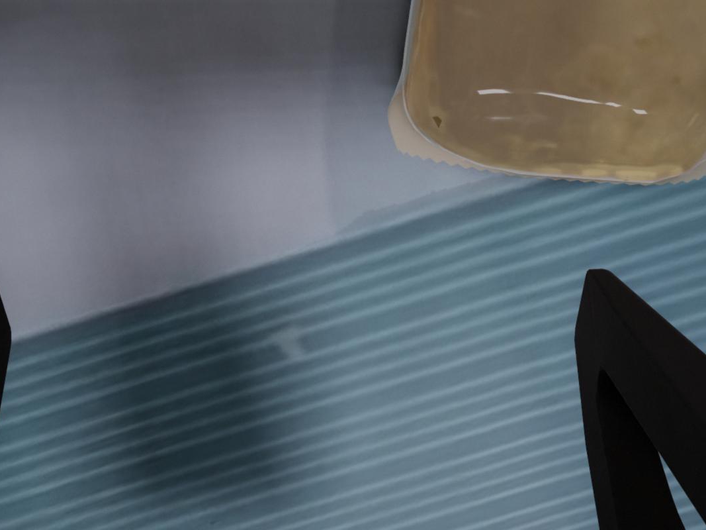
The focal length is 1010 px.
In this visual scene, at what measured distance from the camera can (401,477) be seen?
228mm

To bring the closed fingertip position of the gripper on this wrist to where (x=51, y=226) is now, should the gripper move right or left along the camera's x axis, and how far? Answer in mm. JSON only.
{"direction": "left", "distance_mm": 53}

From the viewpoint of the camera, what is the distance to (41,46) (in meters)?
0.197

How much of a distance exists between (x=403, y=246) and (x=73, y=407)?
79mm

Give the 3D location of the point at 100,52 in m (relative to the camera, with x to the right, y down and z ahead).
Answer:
(-0.049, -0.041, 0.198)

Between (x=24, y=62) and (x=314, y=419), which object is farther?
(x=314, y=419)

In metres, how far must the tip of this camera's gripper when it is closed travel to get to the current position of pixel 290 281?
0.064

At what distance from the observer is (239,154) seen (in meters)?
0.205

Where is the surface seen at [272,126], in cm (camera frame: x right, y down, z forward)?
(-1.6, -2.8, 20.4)

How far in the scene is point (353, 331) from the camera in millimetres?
217

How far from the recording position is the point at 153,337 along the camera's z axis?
0.215 meters

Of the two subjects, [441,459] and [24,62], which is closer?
[24,62]

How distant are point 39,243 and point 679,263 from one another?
13.5cm

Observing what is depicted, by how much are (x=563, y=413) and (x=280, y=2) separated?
108 mm

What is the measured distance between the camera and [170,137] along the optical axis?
0.203 m

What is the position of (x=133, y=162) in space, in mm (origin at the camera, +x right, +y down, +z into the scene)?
(-44, -21, 204)

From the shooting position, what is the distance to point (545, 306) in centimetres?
21.8

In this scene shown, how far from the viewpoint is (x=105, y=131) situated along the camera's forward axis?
0.202m

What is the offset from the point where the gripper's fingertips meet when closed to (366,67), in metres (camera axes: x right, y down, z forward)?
(0.012, -0.045, 0.052)

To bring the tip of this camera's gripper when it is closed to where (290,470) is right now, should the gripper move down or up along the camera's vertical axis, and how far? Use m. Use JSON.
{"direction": "down", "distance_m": 0.041}

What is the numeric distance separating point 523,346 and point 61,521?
4.32 inches

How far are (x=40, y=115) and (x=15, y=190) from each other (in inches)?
0.64

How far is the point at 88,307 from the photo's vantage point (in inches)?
8.37

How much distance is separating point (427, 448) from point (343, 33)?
0.303 feet
